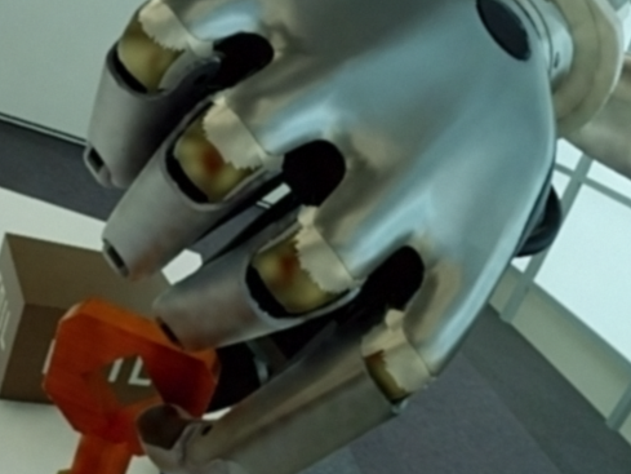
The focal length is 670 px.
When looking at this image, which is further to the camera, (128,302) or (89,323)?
(128,302)

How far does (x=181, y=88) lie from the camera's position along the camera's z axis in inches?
4.00

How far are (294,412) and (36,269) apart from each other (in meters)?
0.369

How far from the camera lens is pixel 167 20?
0.093m

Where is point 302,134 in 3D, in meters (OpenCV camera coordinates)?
(-0.002, -0.015, 0.095)

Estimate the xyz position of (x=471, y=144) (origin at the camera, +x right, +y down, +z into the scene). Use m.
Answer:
(0.027, -0.016, 0.113)

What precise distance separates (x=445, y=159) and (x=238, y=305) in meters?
0.041

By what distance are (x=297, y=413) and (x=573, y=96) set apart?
0.121m

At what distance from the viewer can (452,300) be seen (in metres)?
0.102

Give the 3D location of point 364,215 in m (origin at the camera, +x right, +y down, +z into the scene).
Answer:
(0.007, -0.003, 0.094)

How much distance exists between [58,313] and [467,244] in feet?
1.098

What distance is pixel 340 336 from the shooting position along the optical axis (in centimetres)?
10.5

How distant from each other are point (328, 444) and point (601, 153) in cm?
28.4

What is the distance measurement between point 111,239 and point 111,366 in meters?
0.331

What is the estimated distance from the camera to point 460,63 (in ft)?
0.393

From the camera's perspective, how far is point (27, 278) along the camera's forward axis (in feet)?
1.313

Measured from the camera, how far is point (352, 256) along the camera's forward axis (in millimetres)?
92

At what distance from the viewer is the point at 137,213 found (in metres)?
0.105

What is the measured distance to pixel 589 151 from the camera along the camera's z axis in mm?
340
